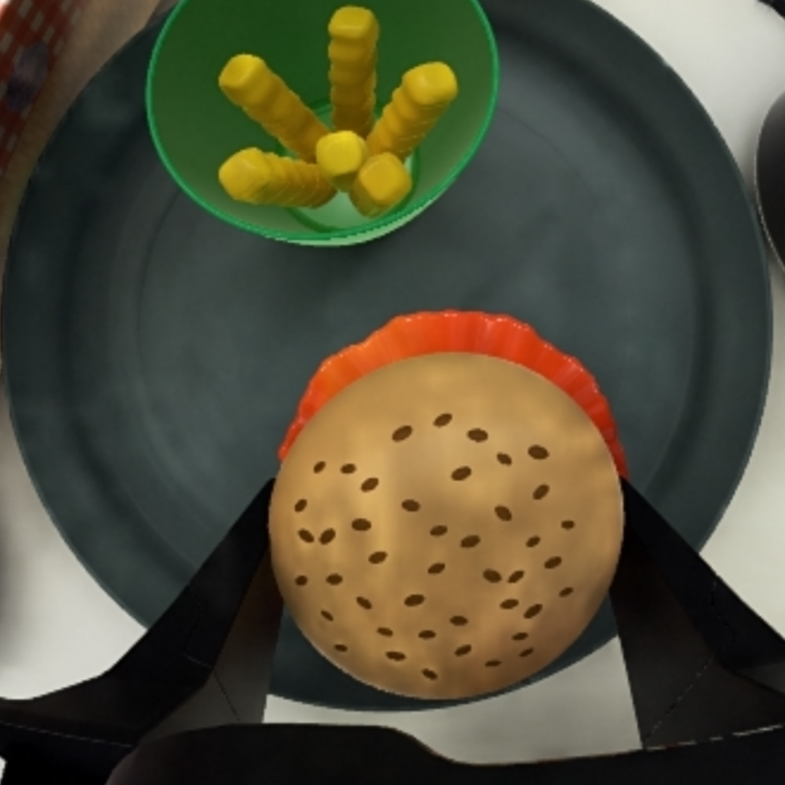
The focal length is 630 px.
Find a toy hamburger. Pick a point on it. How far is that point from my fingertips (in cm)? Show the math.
Where the fingertips would meet: pixel (442, 495), depth ≈ 13.4 cm
Toy hamburger: pixel (441, 498), depth ≈ 9.7 cm
Forward = object depth - fingertip depth = 9.7 - 13.4 = -3.7 cm
Right of the fingertips ≈ -0.3 cm
Down from the fingertips ≈ -0.3 cm
Total distance = sqrt(forward^2 + right^2 + down^2) = sqrt((-3.7)^2 + (-0.3)^2 + (-0.3)^2) = 3.7 cm
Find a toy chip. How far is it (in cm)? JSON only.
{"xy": [362, 24], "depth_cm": 13.9}
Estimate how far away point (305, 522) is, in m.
0.10
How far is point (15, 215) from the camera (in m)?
0.17
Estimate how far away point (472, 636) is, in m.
0.10
